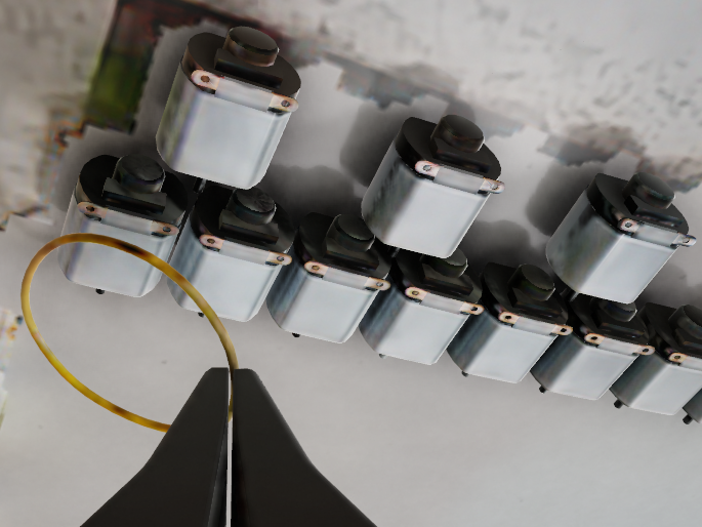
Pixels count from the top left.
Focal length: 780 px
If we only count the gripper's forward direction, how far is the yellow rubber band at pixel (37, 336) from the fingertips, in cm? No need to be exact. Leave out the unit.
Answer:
2
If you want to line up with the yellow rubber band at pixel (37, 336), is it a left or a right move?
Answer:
left
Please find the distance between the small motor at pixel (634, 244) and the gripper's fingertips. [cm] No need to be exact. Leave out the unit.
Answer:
8
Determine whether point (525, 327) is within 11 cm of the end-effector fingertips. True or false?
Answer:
True
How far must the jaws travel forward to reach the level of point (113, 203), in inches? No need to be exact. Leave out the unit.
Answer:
1
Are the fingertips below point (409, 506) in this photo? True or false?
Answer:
False
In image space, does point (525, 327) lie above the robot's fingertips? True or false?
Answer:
True
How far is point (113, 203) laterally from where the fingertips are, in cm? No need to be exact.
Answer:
2 to the left
